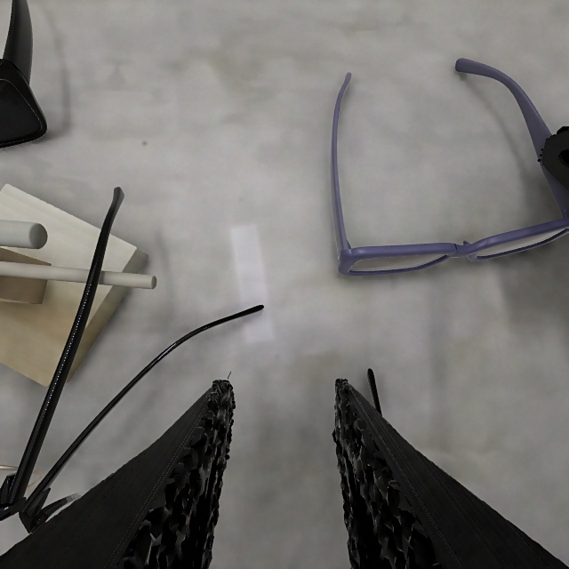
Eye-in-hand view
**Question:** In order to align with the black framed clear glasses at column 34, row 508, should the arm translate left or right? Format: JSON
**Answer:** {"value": "left"}

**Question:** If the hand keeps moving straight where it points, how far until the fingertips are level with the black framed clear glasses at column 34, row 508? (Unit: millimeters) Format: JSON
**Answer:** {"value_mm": 7}

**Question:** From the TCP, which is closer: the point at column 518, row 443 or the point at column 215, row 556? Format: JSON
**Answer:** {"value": "point at column 215, row 556"}

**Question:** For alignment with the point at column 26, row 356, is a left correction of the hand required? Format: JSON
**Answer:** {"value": true}

